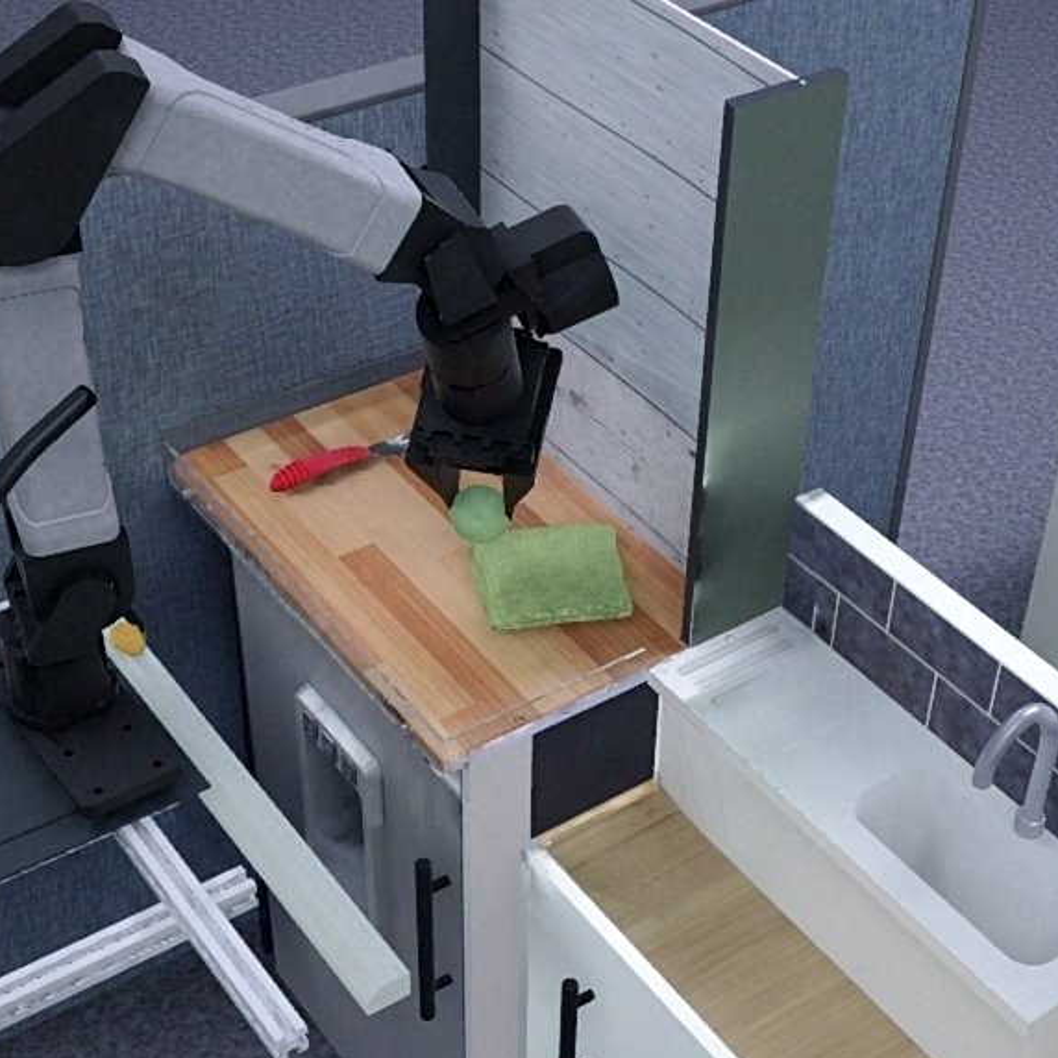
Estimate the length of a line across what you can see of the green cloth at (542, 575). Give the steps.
Physical span ≈ 10.7 cm
Endpoints: (475, 583), (623, 567)
Span in the image = √((623 - 475)² + (583 - 567)²) = 149 px
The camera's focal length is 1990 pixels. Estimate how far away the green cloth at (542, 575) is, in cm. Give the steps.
Depth = focal length × physical span / span in the image = 1990 × 10.7 / 149 = 142.9 cm
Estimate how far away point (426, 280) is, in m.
1.160
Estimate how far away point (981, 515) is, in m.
2.526
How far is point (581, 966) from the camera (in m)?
1.393
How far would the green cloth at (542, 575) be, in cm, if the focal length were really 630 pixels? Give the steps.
Depth = focal length × physical span / span in the image = 630 × 10.7 / 149 = 45.2 cm
